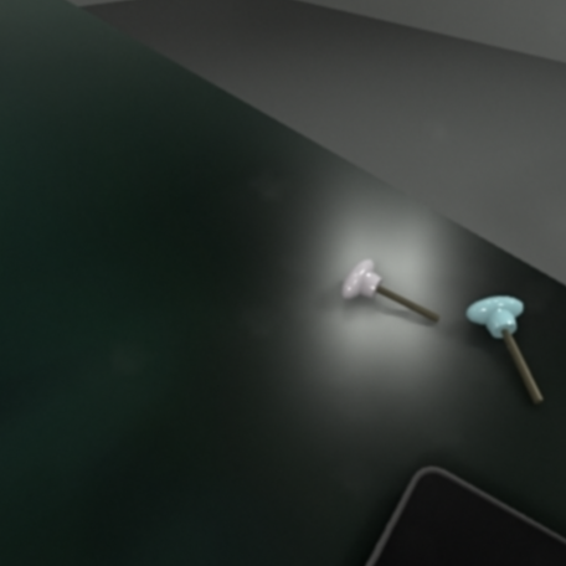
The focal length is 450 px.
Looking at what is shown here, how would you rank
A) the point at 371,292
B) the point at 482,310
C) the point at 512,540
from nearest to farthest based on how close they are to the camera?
1. the point at 512,540
2. the point at 482,310
3. the point at 371,292

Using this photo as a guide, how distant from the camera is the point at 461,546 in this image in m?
0.15

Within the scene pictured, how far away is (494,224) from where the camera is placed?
56.79 inches

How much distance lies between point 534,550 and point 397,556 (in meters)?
0.04

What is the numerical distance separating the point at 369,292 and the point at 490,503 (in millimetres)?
111

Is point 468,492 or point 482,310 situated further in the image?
point 482,310

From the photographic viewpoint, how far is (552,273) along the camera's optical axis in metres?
1.25

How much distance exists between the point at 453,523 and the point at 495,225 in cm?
147.5

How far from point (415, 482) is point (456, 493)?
14 mm

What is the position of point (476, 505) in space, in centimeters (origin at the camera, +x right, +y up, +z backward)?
(6.7, -7.5, -15.6)

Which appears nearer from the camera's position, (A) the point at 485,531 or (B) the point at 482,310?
(A) the point at 485,531

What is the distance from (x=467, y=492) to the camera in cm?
16.0

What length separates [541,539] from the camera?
5.76 inches

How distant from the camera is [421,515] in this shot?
0.16 metres

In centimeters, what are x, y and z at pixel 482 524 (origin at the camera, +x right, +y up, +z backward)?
(6.7, -7.9, -15.2)

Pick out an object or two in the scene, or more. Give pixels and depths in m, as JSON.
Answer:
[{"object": "white screw knob", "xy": [364, 284], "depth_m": 0.237}, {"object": "blue knob", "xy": [480, 313], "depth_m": 0.213}]

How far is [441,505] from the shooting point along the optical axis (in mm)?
158

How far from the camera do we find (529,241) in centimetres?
135.9
